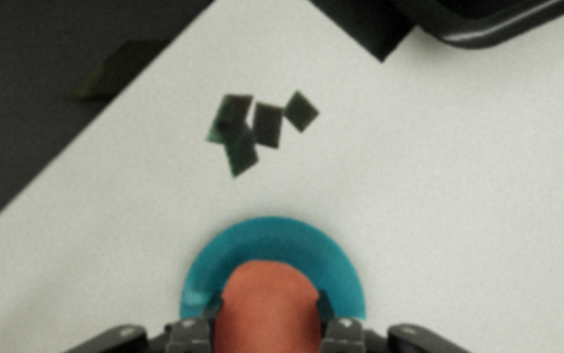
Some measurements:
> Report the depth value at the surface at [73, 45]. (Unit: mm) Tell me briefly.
Roughly 961 millimetres from the viewpoint.
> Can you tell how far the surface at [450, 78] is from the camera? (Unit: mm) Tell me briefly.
Its depth is about 191 millimetres.
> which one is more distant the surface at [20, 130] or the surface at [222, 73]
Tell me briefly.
The surface at [20, 130] is deeper.
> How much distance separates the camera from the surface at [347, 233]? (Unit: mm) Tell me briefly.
The surface at [347, 233] sits about 188 millimetres away.
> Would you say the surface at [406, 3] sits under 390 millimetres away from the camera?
Yes
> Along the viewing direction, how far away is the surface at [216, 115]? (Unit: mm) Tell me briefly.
Estimated at 189 millimetres.
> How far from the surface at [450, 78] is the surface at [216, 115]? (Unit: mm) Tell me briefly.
Roughly 146 millimetres.
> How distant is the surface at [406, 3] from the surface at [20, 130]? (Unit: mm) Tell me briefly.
Around 1184 millimetres.
